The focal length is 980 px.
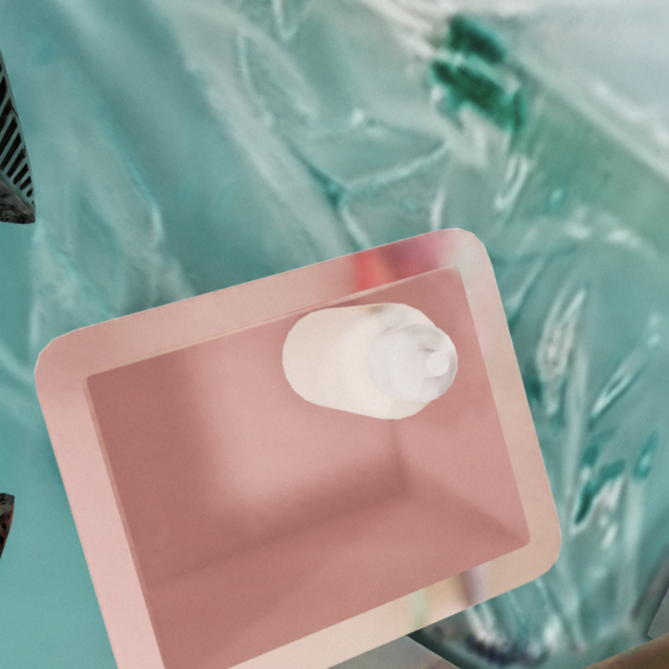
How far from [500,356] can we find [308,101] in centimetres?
13.1

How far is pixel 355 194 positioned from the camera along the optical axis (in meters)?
0.369

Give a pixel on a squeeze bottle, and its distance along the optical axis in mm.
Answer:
(402,353), 271 mm

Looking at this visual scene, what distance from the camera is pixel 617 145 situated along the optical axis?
405mm

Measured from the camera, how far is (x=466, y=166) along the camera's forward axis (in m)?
0.384

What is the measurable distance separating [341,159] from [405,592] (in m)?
0.164

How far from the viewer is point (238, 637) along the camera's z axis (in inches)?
11.19

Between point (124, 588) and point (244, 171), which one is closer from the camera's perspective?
point (124, 588)

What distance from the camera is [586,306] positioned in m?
0.400

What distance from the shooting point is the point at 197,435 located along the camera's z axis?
346 millimetres

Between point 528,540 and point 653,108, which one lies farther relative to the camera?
point 653,108

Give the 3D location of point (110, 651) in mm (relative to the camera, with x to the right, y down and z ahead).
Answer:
(-77, 109, 340)

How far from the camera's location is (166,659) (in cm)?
28.1

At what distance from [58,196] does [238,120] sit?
2.74 inches

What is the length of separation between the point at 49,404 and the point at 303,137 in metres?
0.156

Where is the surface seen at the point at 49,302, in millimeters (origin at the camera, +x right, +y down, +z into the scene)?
(-97, -11, 334)

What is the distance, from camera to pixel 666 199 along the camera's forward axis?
41.3 centimetres
